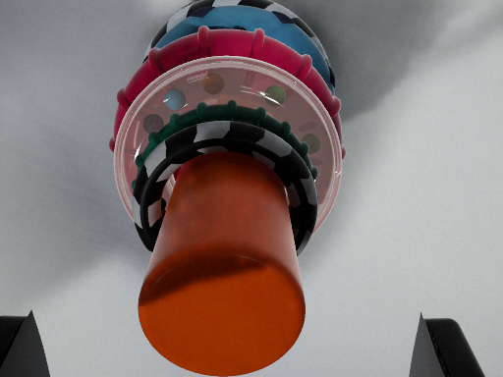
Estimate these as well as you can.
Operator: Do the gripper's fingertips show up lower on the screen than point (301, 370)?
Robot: No.
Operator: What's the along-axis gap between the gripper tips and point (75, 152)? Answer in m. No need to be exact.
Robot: 0.20 meters.
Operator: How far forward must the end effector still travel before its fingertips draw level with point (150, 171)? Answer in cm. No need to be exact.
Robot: 5 centimeters.
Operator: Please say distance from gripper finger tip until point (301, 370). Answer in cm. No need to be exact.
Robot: 30 centimeters.
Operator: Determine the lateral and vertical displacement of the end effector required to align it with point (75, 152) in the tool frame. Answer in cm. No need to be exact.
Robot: Left: 10 centimeters; down: 5 centimeters.
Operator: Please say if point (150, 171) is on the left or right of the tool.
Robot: Left.
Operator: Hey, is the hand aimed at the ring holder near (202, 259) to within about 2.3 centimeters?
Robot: Yes.
